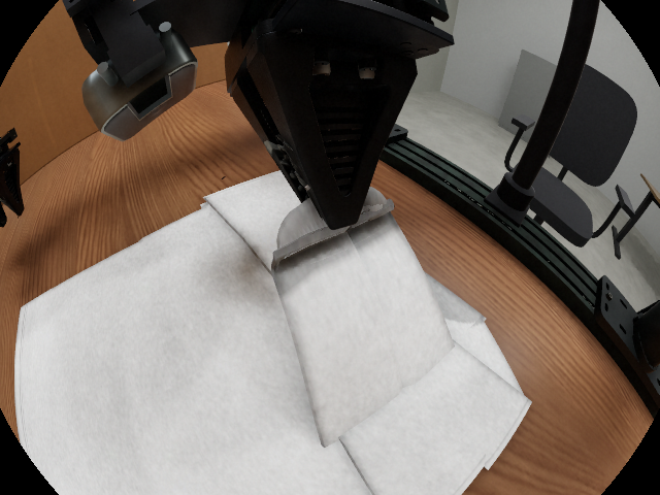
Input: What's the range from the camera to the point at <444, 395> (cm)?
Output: Close to 12.1 cm.
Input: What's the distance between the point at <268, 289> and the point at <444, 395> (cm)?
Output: Looks like 13.3 cm.
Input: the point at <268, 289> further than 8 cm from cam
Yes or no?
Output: yes
